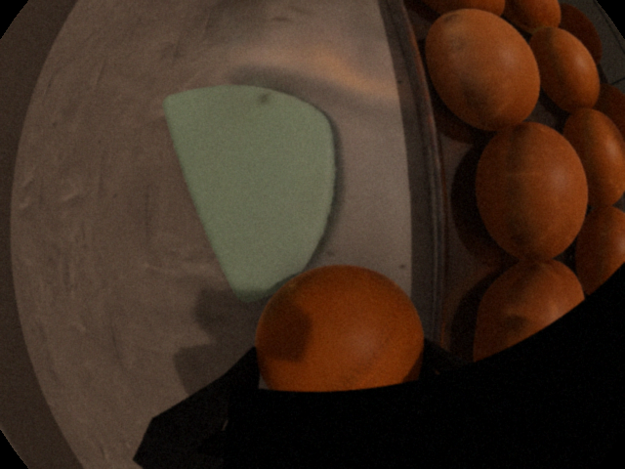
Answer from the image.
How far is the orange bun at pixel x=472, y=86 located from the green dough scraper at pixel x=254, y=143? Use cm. 14.5 cm.
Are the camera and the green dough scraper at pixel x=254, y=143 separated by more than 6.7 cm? Yes.
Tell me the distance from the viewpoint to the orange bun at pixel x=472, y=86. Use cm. 11.5 cm.
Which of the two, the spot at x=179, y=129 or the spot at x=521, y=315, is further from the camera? The spot at x=179, y=129.
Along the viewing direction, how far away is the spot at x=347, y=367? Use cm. 9.6 cm.
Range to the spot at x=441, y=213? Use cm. 13.6 cm.
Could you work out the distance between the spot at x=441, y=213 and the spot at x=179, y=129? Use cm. 18.6 cm.
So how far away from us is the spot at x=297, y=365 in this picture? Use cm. 10.0 cm.
